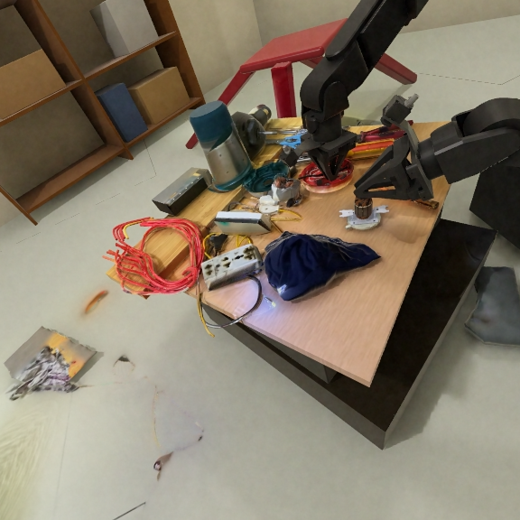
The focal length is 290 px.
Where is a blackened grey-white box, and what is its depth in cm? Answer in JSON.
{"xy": [217, 273], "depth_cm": 51.3}
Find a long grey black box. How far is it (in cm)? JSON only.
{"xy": [168, 199], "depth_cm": 69.8}
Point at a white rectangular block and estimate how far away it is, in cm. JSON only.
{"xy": [228, 225], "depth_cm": 60.2}
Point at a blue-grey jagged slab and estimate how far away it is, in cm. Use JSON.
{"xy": [507, 329], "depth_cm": 57.9}
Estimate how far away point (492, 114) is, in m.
0.343
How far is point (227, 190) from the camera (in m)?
0.705
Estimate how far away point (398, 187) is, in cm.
43.2
